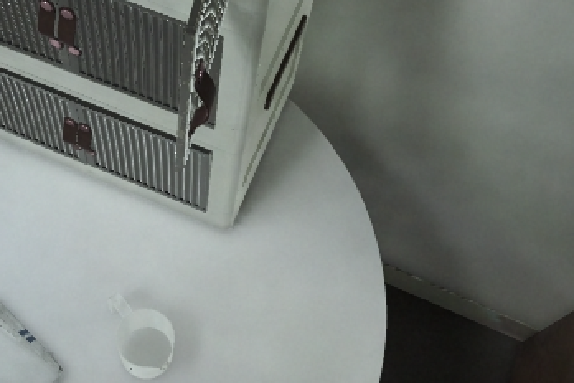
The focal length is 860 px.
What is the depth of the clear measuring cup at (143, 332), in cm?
117.1
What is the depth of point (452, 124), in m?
1.413
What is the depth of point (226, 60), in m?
0.906
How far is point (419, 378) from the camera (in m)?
1.947
